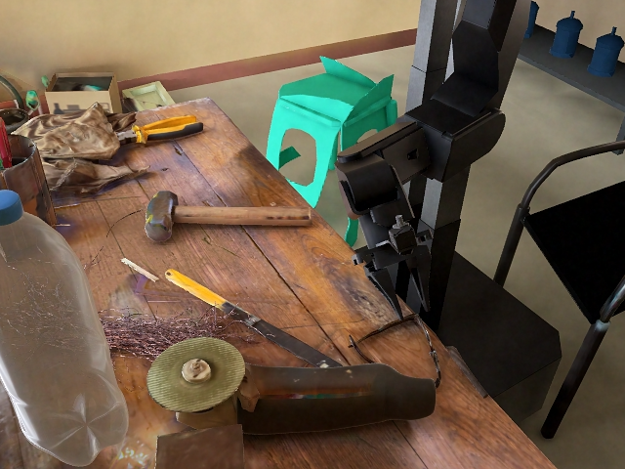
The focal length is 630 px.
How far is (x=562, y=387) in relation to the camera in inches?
60.75

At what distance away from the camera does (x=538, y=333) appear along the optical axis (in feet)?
5.31

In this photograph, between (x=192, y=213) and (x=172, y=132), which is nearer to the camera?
(x=192, y=213)

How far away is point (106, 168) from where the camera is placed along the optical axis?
3.727 ft

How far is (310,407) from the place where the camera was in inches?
27.18

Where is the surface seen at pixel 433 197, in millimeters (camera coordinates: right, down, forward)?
(258, -78, 1344)

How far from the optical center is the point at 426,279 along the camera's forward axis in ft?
2.66

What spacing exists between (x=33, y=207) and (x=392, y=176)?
54.6cm

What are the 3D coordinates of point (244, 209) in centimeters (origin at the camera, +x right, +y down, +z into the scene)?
(-11.1, -4.1, 102.1)

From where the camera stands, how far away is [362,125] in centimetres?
212.9

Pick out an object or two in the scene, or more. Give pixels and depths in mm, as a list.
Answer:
- black chair (595, 235): 1624 mm
- clear water bottle (53, 309): 544 mm
- green plastic stool (354, 96): 2190 mm
- brown cloth rag (89, 128): 1178 mm

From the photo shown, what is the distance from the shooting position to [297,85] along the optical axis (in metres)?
2.25

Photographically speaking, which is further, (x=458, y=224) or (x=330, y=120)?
(x=330, y=120)

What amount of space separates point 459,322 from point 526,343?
17.2 centimetres

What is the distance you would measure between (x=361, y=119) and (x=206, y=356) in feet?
5.06

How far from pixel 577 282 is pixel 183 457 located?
3.778 ft

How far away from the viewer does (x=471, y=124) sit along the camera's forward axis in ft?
3.12

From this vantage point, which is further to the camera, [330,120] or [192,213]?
[330,120]
